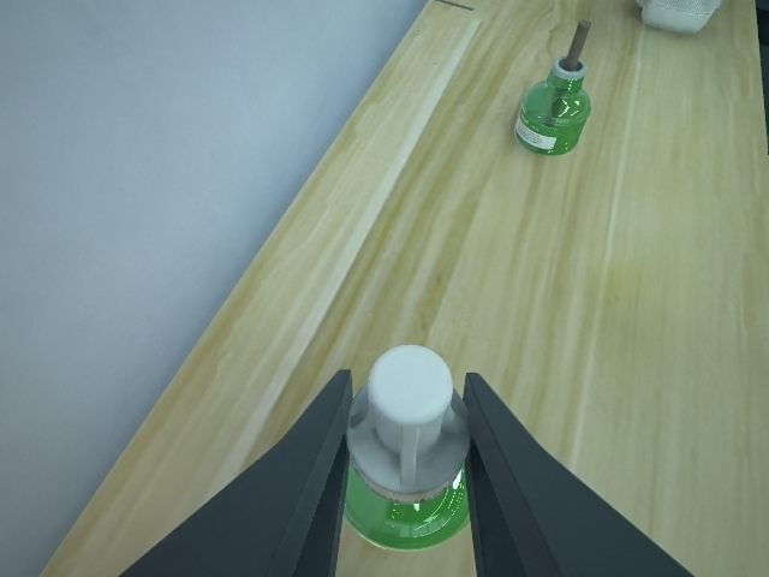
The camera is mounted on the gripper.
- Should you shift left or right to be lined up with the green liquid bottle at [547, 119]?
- Right
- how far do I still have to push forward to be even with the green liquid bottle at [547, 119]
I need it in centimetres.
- About 23.8 cm
